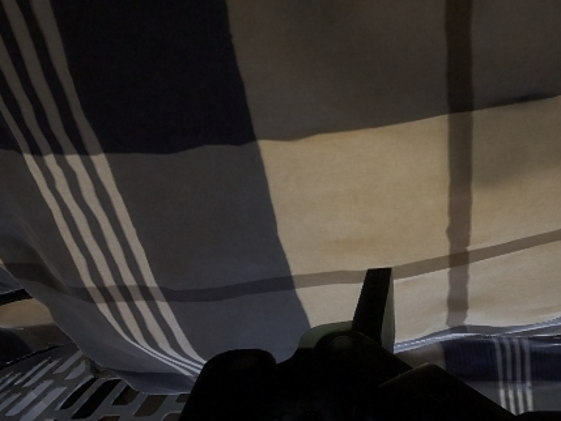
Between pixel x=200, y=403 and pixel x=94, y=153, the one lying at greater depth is pixel x=94, y=153.
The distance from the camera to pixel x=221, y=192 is 23.9 cm.
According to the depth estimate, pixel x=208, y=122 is 22.3 cm from the camera.
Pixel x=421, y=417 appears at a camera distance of 8.0 cm.
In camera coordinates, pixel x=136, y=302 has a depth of 28.7 cm.
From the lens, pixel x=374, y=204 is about 23.1 cm away.
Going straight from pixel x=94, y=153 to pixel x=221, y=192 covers 4.9 cm.
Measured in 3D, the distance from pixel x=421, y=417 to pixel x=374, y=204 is 15.5 cm.
